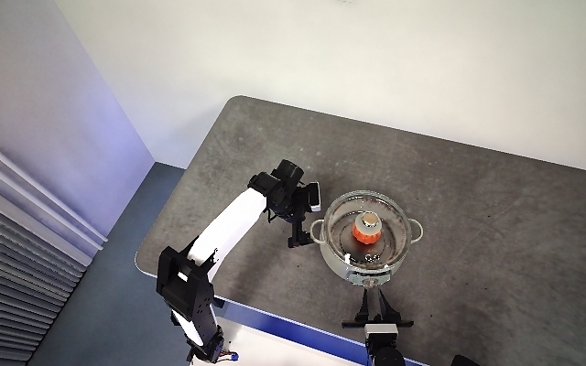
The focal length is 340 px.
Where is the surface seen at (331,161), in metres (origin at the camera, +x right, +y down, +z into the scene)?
(0.139, -0.077, 1.202)

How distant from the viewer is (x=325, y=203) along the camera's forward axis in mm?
1112

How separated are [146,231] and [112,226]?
203 millimetres

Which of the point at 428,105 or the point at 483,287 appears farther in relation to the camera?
the point at 428,105

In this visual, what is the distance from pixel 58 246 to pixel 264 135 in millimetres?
1112

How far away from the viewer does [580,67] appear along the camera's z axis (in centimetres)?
89.6

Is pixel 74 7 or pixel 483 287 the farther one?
pixel 74 7

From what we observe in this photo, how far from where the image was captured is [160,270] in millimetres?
566

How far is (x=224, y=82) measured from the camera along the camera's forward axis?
4.467ft

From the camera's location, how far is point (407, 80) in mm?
1093

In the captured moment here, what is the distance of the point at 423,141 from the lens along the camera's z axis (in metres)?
1.241

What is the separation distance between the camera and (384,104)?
1.204 metres

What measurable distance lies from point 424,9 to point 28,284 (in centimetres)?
181.0

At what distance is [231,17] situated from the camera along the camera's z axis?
1.100 metres

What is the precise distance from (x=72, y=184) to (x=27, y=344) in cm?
76.0

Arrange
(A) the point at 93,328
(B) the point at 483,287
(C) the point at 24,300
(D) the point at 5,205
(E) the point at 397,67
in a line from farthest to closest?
(A) the point at 93,328, (C) the point at 24,300, (D) the point at 5,205, (E) the point at 397,67, (B) the point at 483,287

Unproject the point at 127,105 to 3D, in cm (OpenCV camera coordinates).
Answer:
(-84.2, -39.4, 171.8)
